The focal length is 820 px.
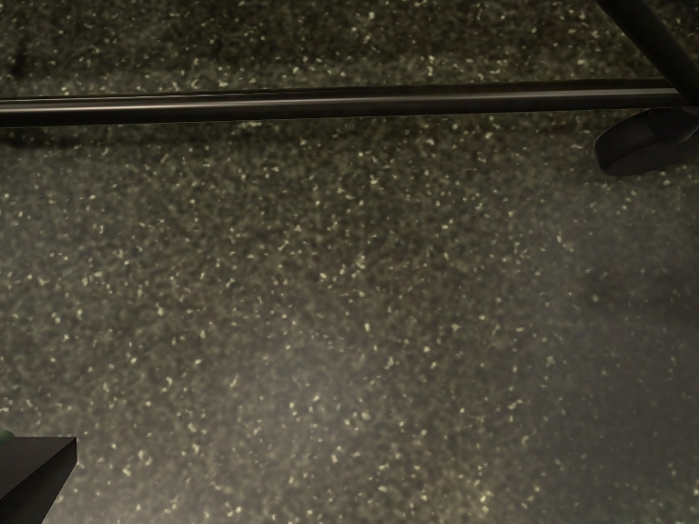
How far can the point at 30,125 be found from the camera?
2.035ft

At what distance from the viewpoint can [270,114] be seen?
24.26 inches

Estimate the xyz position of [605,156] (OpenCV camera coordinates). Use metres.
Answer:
(0.222, -0.091, 0.706)

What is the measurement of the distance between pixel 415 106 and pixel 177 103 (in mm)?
179

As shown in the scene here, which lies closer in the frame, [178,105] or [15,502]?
[15,502]

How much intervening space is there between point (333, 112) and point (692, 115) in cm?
27.3

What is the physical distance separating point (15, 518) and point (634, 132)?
0.673 metres

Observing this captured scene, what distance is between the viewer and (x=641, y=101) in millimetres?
614

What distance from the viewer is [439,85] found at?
617 mm

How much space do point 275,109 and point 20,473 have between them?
21.64 inches

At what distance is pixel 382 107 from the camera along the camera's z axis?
614 millimetres

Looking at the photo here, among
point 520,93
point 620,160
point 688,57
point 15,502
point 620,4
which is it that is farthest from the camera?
point 620,160

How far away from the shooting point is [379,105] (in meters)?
0.614

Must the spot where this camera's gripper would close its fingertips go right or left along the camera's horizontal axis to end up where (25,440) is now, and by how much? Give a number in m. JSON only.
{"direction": "left", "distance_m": 0.044}

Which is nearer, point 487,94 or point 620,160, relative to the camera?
point 487,94

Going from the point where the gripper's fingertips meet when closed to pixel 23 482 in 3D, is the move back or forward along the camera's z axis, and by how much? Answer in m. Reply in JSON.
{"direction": "back", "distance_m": 0.031}

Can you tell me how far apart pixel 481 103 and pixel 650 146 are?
170mm

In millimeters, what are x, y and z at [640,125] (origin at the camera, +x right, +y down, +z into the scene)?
(242, -114, 678)

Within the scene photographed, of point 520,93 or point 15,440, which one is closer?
point 15,440

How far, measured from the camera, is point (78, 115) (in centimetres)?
61.5

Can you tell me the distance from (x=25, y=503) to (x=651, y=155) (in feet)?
2.302

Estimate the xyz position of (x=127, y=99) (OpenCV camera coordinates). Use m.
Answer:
(-0.167, -0.122, 0.614)

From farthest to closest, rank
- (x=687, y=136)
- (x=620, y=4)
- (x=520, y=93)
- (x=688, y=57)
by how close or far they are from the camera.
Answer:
1. (x=687, y=136)
2. (x=520, y=93)
3. (x=688, y=57)
4. (x=620, y=4)

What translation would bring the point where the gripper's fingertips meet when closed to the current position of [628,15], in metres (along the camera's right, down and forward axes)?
(0.162, -0.179, 0.383)

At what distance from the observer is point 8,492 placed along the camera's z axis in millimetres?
76

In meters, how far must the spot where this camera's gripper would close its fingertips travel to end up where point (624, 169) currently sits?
0.678

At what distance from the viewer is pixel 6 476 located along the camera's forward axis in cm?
8.1
